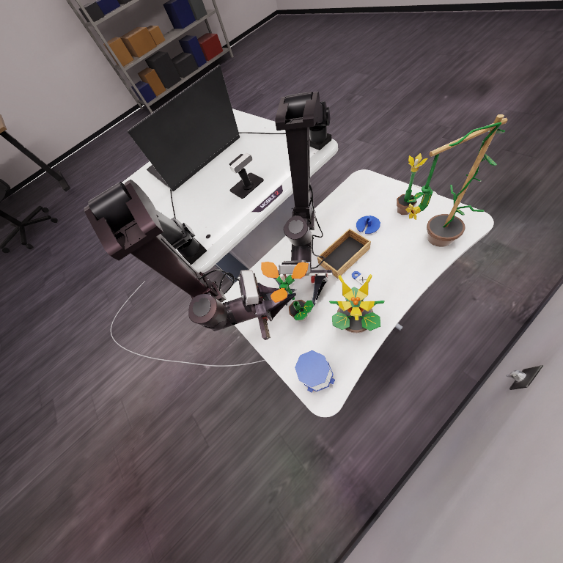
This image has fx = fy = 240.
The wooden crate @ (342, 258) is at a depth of 0.708 m.
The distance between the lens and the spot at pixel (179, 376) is 1.382 m.
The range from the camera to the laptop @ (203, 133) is 0.895 m.
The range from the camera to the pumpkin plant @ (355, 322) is 0.563 m.
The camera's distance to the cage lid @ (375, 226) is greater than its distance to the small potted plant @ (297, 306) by 0.132 m.
